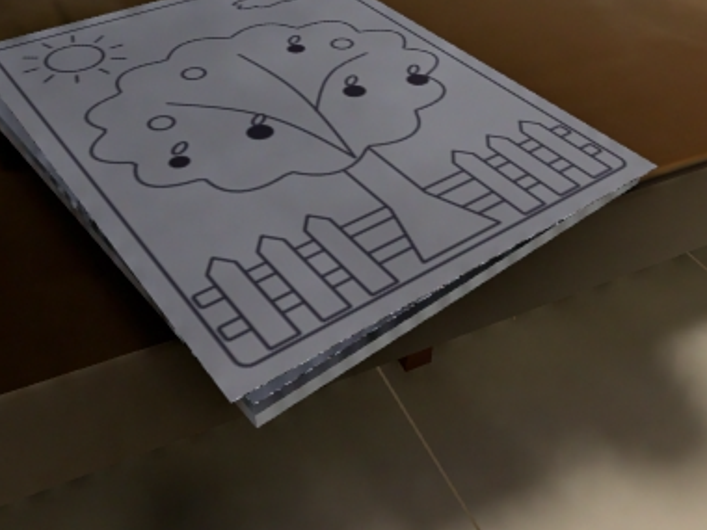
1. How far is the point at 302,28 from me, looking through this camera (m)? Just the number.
0.186
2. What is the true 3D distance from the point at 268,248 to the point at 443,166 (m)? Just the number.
0.039
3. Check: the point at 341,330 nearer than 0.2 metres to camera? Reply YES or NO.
YES.
